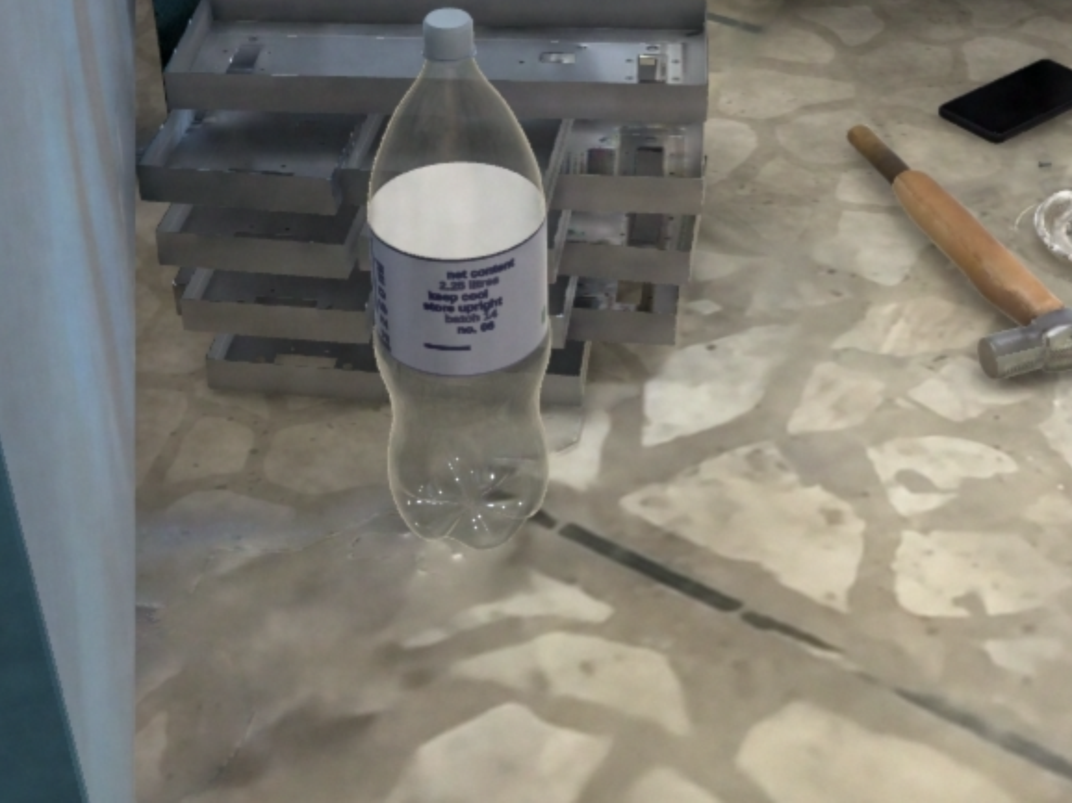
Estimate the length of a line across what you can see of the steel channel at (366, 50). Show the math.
True size: about 38.9 cm
Opposite edges: (176, 46), (708, 59)
Size in the image = sqrt((708 - 176)^2 + (59 - 46)^2) = 532 px
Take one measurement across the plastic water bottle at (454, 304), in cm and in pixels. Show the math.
True size: about 10.4 cm
Opposite edges: (374, 307), (547, 302)
Size in the image = sqrt((547 - 374)^2 + (307 - 302)^2) = 173 px
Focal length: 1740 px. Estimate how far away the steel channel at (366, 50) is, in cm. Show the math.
Distance from the camera = focal length * true size / size in the image = 1740 * 38.9 / 532 = 127.2 cm
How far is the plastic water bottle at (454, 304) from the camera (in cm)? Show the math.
Distance from the camera = focal length * true size / size in the image = 1740 * 10.4 / 173 = 104.6 cm
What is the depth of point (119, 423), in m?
0.989
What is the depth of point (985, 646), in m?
1.061
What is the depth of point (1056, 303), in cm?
128.4
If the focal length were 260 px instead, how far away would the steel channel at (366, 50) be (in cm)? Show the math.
Distance from the camera = focal length * true size / size in the image = 260 * 38.9 / 532 = 19.0 cm
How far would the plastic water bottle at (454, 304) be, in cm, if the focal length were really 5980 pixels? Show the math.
Distance from the camera = focal length * true size / size in the image = 5980 * 10.4 / 173 = 359.5 cm
